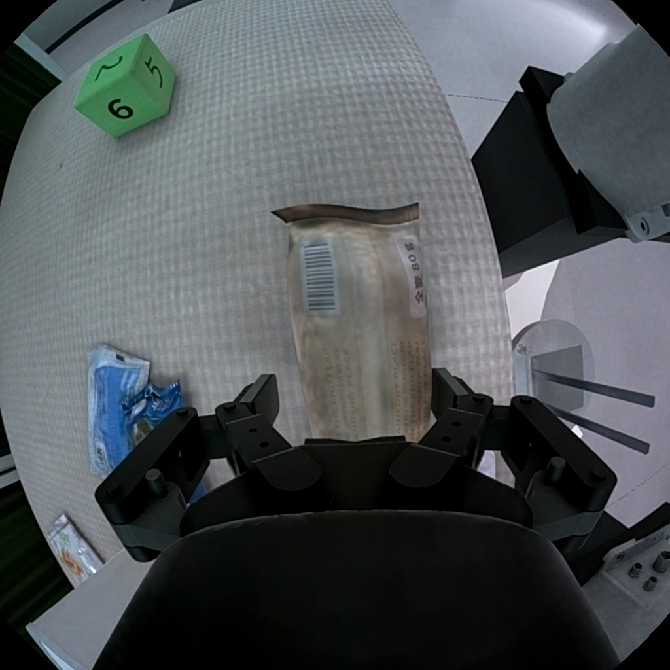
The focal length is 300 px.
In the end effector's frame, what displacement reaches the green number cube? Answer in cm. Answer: It needs 20.2 cm left, 23.1 cm up and 2.7 cm forward.
